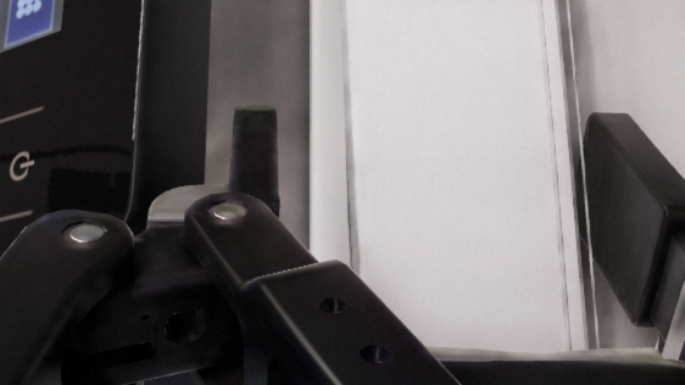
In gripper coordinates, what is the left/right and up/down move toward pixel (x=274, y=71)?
27 mm left and 10 mm down
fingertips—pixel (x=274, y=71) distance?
73 mm
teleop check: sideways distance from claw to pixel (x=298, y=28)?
21 mm left
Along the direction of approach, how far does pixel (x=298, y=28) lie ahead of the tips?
76 mm
